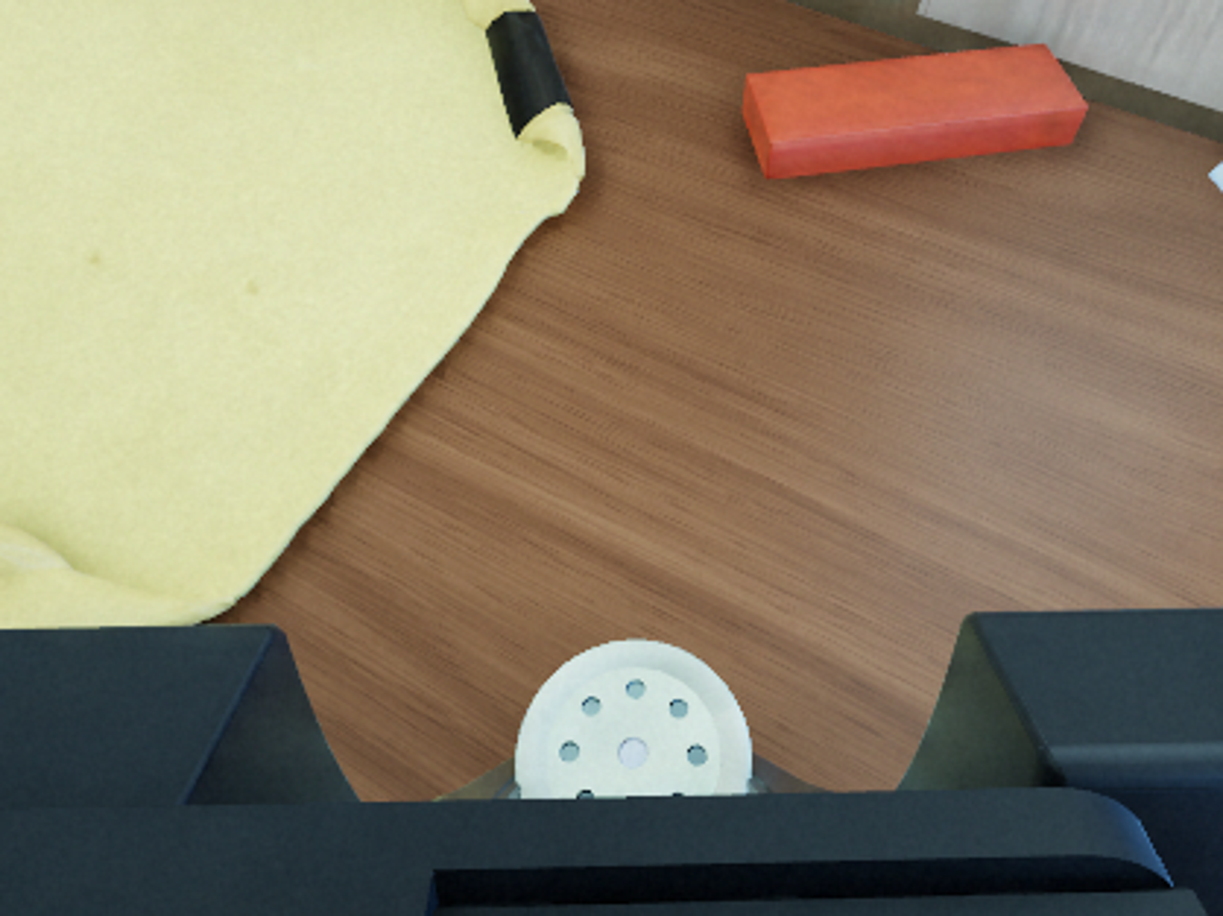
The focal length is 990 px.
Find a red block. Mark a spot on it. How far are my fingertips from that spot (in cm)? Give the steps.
Where the fingertips would meet: at (627, 768), depth ~ 15.3 cm
Red block: at (928, 89), depth ~ 26.7 cm
Ahead = object depth - fingertip depth = 26.7 - 15.3 = 11.4 cm
Right of the fingertips ~ 7.8 cm
Down from the fingertips ~ -13.2 cm
Straight-line distance = sqrt(ahead**2 + right**2 + down**2) = sqrt(11.4**2 + 7.8**2 + (-13.2)**2) = 19.1 cm
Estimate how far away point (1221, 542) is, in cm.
20.2
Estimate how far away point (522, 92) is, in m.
0.273
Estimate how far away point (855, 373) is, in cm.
22.6
